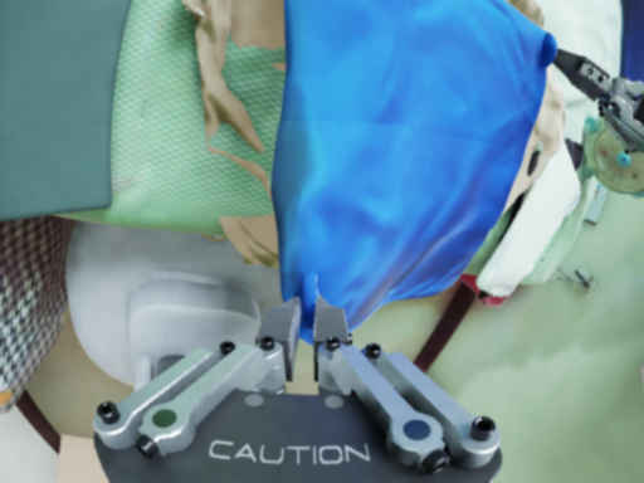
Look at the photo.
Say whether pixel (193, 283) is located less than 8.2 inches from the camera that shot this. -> No
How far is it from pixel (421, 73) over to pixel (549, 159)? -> 16.3 inches
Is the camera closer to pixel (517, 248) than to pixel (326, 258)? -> No
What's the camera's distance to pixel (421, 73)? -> 5.3 inches
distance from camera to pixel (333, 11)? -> 4.2 inches
